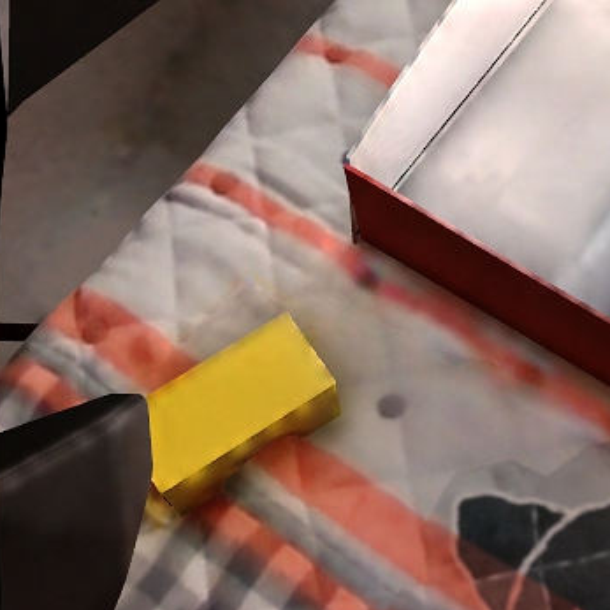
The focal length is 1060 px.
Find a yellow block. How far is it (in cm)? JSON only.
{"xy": [201, 435], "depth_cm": 30.6}
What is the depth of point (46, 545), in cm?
9.2
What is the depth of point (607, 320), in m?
0.302
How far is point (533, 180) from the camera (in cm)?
36.7
